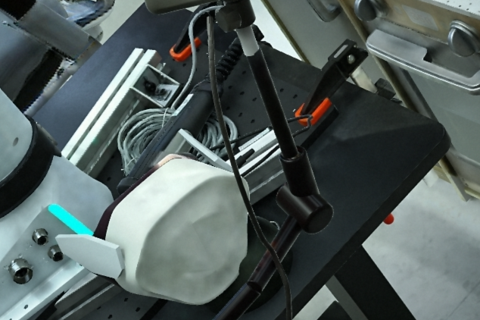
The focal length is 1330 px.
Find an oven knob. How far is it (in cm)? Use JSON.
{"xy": [458, 38], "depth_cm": 173.1}
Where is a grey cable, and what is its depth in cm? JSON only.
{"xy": [150, 116], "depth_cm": 159.6}
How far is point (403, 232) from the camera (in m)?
2.284
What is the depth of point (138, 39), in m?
1.793
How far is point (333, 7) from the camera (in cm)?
202.9
